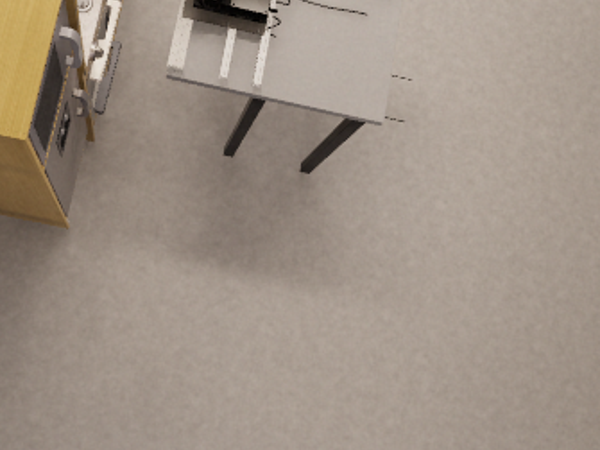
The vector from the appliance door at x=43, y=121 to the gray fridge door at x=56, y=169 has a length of 1.1 feet.
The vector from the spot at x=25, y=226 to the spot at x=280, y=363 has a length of 3.1 feet.
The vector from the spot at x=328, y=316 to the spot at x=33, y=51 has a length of 4.7 feet.
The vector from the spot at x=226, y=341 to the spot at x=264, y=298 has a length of 0.6 feet.
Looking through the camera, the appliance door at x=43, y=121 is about 4.6 feet away.
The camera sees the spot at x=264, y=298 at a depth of 7.8 feet.
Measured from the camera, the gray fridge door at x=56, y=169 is 5.6 feet away.
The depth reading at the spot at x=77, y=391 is 7.2 feet.
